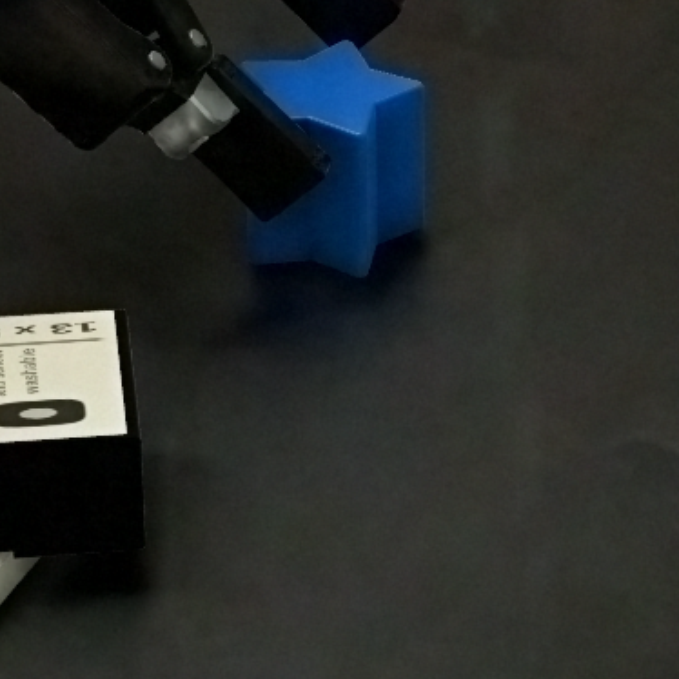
**How far from point (196,472) is point (17,80), in centimeters? No need to be exact.**
10 cm

**Straight-line distance, point (20,576) to point (581,353), in centimeters? No need to be exact.**
15 cm

**How far off is point (17,80) from whoever took this picture, in centimeters? No need to be exact.**
111 cm

**Tell me if point (49,465) is beyond 60 cm from the camera. True or false?**
true

**How far away from the viewer does point (316,367) sit, in centimeters? No need to be exact.**
114 cm

**Depth to point (295,175), please. Measure in centimeters. No need to be exact.**
114 cm

**How much distance separates the camera from point (581,353), in centimeters? No need to be exact.**
115 cm

**In the actual world, point (316,367) is how far from point (295,175), in centimeters? No need to be exact.**
4 cm

